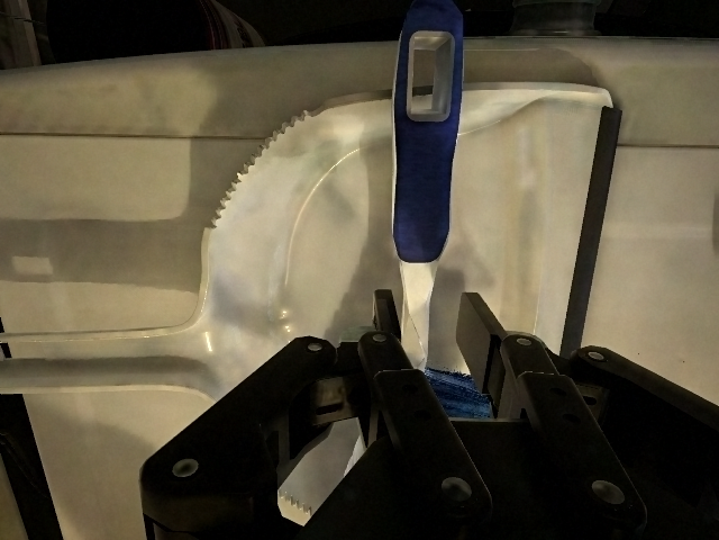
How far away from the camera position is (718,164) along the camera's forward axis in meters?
0.22

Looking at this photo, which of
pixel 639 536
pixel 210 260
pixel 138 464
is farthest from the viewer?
pixel 138 464

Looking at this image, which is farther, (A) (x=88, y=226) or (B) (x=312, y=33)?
(B) (x=312, y=33)

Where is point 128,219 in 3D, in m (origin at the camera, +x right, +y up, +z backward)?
(-0.132, 0.028, -0.251)

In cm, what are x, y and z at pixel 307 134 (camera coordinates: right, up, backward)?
(-2.4, 6.1, -19.9)

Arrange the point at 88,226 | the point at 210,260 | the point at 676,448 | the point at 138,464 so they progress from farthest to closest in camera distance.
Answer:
1. the point at 138,464
2. the point at 88,226
3. the point at 210,260
4. the point at 676,448

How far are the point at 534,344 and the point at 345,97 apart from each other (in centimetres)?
11.9

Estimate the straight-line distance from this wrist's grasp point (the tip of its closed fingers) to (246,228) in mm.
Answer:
99

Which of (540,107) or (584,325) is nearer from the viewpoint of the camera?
(540,107)

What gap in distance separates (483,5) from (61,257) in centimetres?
116.0

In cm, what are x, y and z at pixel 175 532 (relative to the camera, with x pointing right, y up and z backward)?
(-3.2, -4.5, -7.6)

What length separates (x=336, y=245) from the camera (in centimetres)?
24.5

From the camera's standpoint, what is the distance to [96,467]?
0.31m

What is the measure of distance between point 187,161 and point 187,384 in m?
0.12

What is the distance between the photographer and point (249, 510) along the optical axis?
7.5 centimetres

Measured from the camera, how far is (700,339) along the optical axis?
0.26 m

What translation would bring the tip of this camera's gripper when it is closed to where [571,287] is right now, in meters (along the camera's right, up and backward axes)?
(0.092, 0.007, -0.071)

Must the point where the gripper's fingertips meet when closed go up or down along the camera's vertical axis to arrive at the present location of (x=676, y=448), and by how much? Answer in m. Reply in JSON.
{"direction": "down", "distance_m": 0.027}

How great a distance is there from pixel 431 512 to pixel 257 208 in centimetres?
17.4

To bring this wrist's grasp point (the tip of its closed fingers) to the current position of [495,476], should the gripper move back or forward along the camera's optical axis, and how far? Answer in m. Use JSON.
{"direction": "back", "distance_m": 0.090}

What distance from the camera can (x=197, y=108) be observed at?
22.7 centimetres

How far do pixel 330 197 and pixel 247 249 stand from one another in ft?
0.17

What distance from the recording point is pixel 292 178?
223 millimetres

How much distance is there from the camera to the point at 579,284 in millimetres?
243

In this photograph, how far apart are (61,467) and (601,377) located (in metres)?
0.36

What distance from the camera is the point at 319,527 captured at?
7.2 centimetres

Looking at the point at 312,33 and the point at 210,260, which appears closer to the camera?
the point at 210,260
